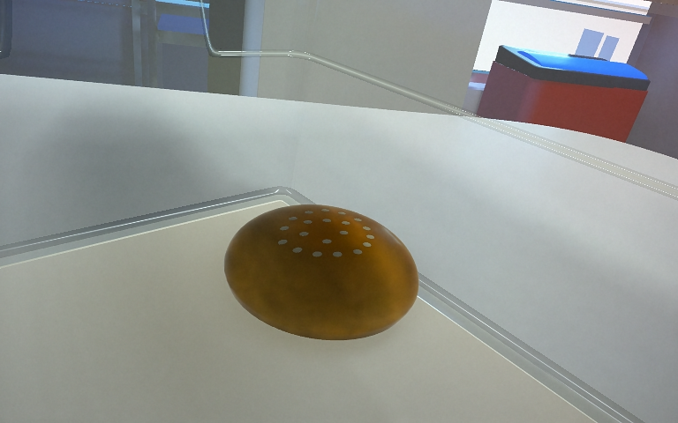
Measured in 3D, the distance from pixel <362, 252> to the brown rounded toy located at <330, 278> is 17 mm.
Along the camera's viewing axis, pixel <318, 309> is 149 mm out.
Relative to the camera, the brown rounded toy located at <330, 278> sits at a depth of 154 mm.
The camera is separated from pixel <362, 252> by 166 mm.
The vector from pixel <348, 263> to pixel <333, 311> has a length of 18 mm.
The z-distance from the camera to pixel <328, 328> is 150 mm.
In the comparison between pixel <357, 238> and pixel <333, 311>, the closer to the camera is pixel <333, 311>.
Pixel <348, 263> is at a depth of 160 mm.
